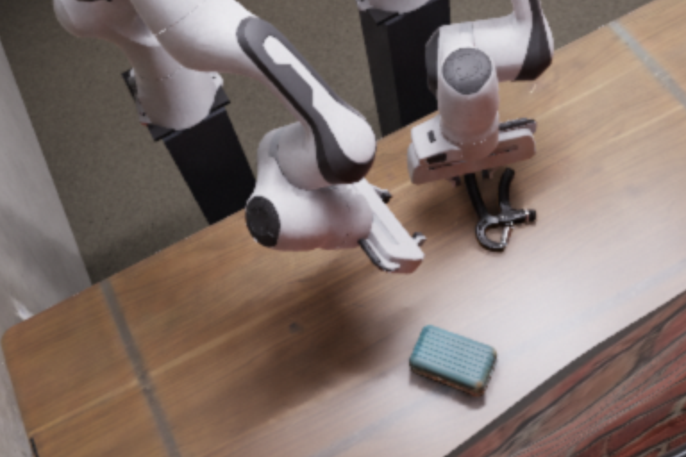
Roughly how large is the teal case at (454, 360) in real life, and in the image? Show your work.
Physical size ≈ 12.1 cm
Endpoints: (414, 345), (491, 374)
Apparent size = √((491 - 414)² + (374 - 345)²) = 82 px
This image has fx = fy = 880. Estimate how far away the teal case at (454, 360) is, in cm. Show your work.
Depth = focal length · physical size / apparent size = 880 · 12.1 / 82 = 129.9 cm
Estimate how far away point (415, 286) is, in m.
1.466
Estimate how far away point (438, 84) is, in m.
1.274
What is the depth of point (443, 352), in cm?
134.8
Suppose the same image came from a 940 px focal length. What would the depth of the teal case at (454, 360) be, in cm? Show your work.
Depth = focal length · physical size / apparent size = 940 · 12.1 / 82 = 138.7 cm
